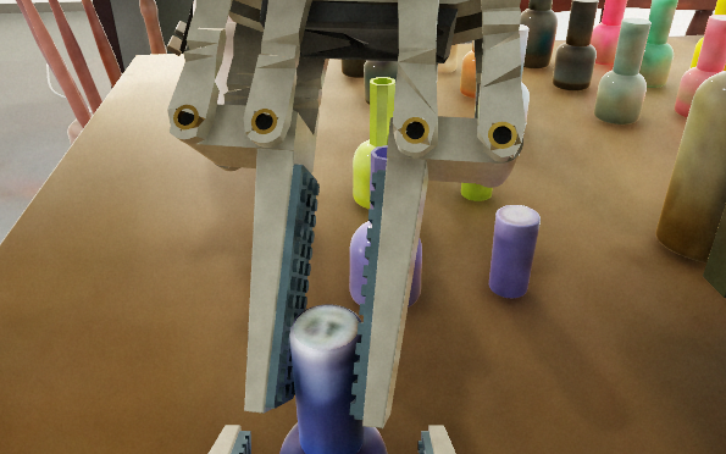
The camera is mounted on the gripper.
* **the point at (334,121) vs the point at (347,388) farther:** the point at (334,121)
* **camera-to-point at (190,136) distance:** 13.9 cm
* **the point at (155,46) distance to camera:** 100.1 cm
* **depth to the point at (441,140):** 13.6 cm
* **direct distance the point at (155,46)–the point at (209,223):** 79.2 cm
